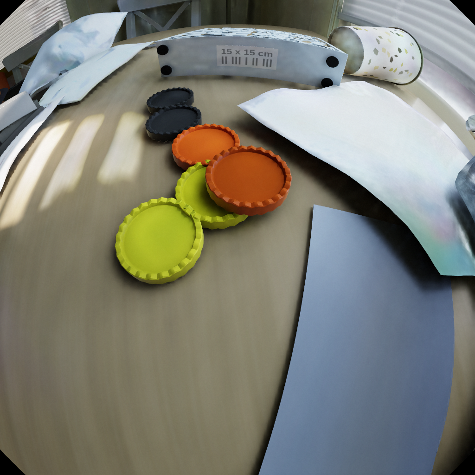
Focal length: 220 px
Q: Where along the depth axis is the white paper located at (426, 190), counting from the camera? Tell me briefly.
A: Depth: 84mm.
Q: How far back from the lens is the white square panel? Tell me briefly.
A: Roughly 138mm.
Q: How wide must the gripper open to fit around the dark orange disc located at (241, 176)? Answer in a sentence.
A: My estimate is 32mm.
